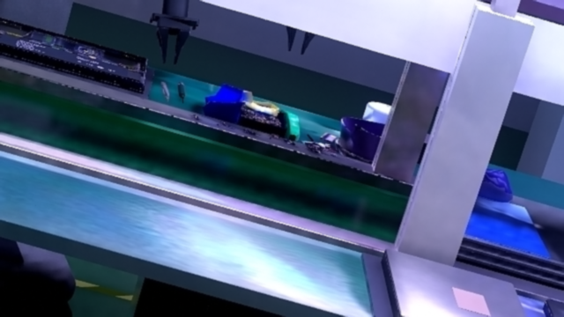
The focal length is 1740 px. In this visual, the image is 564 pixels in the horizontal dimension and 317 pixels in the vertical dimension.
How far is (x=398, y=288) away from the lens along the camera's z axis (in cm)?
285.5

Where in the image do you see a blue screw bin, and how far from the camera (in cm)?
(223,99), 372.8 cm

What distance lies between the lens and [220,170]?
11.064 feet

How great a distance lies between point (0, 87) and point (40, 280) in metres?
0.800

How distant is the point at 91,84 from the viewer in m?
3.591

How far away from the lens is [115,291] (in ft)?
15.501

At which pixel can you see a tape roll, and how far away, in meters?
(272, 108), 3.747 meters

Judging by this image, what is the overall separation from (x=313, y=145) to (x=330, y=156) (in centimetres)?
4.4

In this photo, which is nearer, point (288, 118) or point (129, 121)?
point (129, 121)

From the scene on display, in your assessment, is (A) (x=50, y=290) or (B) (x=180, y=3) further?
(A) (x=50, y=290)

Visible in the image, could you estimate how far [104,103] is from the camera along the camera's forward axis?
3.540 metres

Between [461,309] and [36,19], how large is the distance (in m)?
1.623

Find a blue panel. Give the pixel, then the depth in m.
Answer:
[512,223], 3.350 m

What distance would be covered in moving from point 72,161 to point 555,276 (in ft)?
2.980

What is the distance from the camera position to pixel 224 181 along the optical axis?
10.844 ft

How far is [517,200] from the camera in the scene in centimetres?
354.2

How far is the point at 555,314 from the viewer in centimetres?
299.3

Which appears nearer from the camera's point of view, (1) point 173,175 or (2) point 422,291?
(2) point 422,291

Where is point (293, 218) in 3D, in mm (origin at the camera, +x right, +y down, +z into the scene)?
(21, 108, 3123)

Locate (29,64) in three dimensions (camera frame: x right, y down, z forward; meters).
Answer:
(-0.526, -0.195, 3.628)
